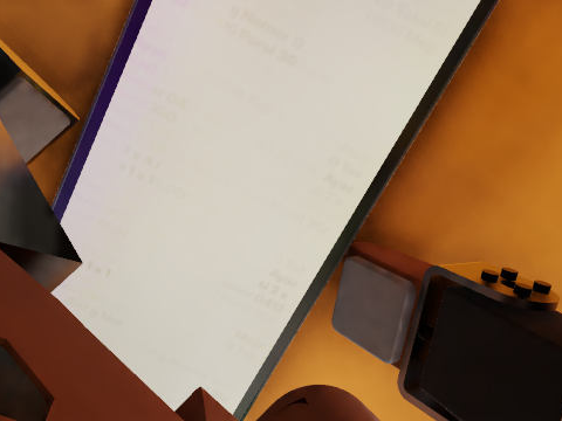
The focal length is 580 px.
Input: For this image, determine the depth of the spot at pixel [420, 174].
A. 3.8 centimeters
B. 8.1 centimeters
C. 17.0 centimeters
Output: C
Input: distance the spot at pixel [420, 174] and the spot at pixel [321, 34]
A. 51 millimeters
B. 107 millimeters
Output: A
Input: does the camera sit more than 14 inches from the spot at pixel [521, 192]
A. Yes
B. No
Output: B
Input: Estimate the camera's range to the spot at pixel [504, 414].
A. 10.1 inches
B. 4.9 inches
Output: B
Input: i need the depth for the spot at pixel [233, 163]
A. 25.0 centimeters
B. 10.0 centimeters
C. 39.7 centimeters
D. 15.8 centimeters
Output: D
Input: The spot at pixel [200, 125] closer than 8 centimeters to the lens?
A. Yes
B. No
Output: B
